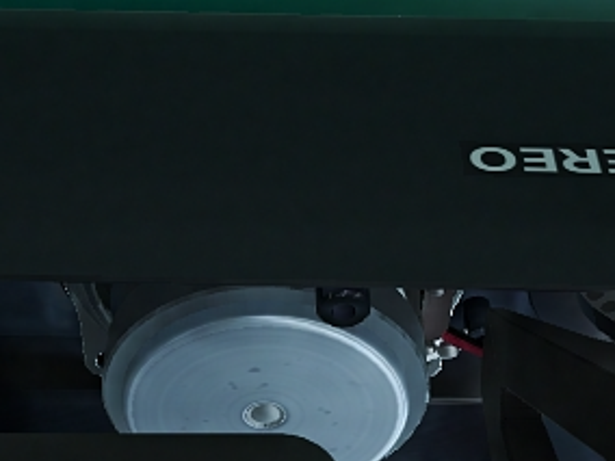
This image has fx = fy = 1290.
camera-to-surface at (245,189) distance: 5.7 inches
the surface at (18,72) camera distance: 6.2 inches
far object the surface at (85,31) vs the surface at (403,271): the surface at (85,31)
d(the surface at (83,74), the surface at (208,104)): 0.7 inches
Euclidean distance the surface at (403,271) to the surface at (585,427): 1.1 inches
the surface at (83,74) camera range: 6.2 inches
